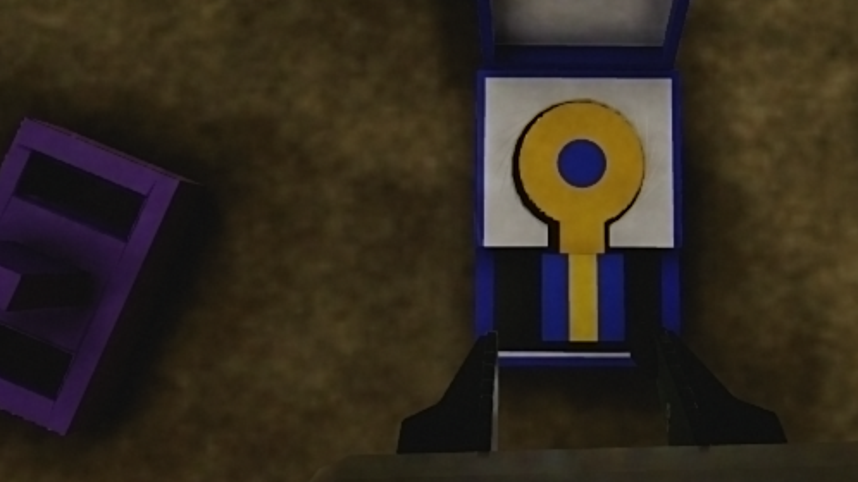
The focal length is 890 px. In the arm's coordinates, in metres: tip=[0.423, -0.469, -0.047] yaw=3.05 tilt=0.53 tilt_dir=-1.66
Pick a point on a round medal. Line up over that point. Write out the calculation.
Round medal: at (586, 167)
Where the gripper would land: (570, 333)
Offset right in the picture ≈ 0.004 m
Offset up in the picture ≈ 0.035 m
Picture right, in the arm's axes = (cos(yaw), sin(yaw)) = (cos(3.05), sin(3.05)) = (-0.996, 0.091)
Picture up, in the arm's axes = (-sin(yaw), cos(yaw)) = (-0.091, -0.996)
Move = offset right × picture right + offset up × picture up = 0.004 × (-0.996, 0.091) + 0.035 × (-0.091, -0.996) = (-0.007, -0.034) m
Target = tip + move = (0.423, -0.469) + (-0.007, -0.034) = (0.416, -0.503) m
Length of the move = √((-0.007)² + (-0.034)²) = 0.035 m
Already lined up (within 0.02 m)? 0.035 ≥ 0.02, so no
